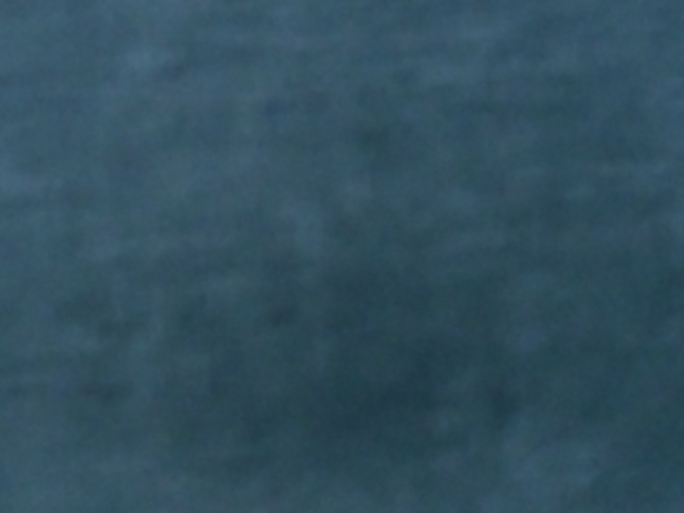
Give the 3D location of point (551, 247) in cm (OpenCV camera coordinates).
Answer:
(3.6, -0.1, 24.1)

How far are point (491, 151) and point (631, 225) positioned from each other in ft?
0.09

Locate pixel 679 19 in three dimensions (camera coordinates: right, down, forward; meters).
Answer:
(0.056, -0.039, 0.238)

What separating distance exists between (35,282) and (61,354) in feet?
0.04

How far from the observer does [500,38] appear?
23.5 centimetres

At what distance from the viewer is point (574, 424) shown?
24.6 cm

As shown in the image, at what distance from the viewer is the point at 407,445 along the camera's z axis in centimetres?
24.3

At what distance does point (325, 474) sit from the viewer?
243 mm

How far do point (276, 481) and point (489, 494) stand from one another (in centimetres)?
3.8

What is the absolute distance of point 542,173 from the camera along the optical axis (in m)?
0.24

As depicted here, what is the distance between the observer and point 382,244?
0.781 feet

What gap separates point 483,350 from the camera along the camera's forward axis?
24.2 centimetres

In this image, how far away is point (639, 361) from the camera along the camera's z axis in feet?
0.80

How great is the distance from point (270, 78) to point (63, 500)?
81 mm

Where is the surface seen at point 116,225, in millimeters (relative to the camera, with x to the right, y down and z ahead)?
(-38, -5, 233)

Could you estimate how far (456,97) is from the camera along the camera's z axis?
0.24 meters
